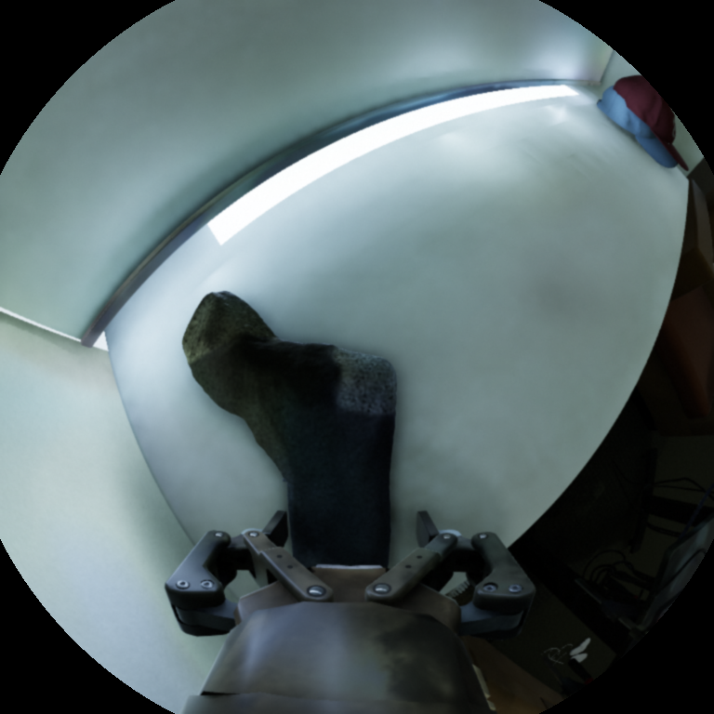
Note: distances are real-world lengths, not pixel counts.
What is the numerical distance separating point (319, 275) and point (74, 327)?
24.6 centimetres

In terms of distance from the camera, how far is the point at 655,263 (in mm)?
191

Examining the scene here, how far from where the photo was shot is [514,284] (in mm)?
202

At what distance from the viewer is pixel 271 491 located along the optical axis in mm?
184

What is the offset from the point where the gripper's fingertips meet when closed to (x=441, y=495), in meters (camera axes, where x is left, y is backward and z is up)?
(-0.063, -0.001, 0.016)

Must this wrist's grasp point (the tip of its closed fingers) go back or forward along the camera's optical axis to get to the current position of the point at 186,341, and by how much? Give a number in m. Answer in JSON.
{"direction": "forward", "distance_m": 0.019}

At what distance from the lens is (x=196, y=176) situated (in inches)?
6.29

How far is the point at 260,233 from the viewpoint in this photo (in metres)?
0.235

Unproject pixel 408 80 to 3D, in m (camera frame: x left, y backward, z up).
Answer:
(-0.053, -0.178, 0.284)

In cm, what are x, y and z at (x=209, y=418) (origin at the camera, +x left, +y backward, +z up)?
(12.1, -20.1, -5.1)

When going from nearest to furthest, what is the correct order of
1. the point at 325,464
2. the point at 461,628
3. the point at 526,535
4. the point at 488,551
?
1. the point at 461,628
2. the point at 488,551
3. the point at 325,464
4. the point at 526,535

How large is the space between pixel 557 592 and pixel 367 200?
99.7cm

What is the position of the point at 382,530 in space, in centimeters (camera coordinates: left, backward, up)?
(-1.7, -16.1, -11.8)

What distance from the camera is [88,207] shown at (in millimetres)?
109

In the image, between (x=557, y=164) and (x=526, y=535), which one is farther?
(x=526, y=535)

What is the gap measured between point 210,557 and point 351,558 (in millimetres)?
104

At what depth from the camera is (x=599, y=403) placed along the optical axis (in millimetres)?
172

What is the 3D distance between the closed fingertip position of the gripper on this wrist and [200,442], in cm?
13.6

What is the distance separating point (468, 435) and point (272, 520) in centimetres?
14.2

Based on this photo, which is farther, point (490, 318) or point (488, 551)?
point (490, 318)

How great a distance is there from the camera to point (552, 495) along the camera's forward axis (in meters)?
0.161

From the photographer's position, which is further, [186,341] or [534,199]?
[534,199]

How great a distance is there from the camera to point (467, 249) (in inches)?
8.35

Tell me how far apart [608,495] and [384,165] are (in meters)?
1.456

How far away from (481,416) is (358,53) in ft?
1.040

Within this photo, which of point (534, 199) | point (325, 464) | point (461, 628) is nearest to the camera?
point (461, 628)

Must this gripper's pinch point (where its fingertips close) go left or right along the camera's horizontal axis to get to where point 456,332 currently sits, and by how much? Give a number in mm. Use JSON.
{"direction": "right", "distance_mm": 78}
